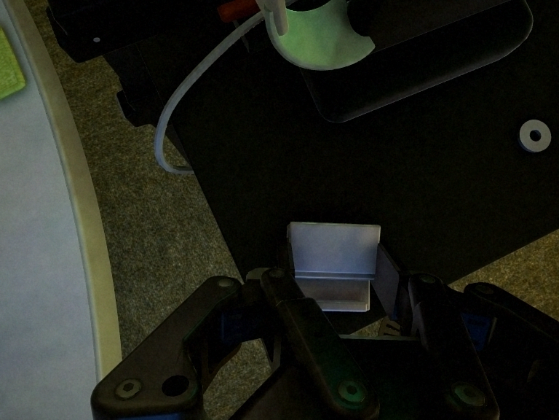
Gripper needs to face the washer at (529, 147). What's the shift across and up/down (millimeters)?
About 120 millimeters to the right and 48 millimeters up.
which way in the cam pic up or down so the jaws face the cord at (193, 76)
It's up.
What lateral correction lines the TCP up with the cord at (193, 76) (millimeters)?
It comes to 68 millimeters to the left.
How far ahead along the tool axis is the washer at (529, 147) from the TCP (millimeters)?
Around 40 millimeters to go.
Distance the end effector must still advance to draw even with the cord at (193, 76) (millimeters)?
28 millimeters.
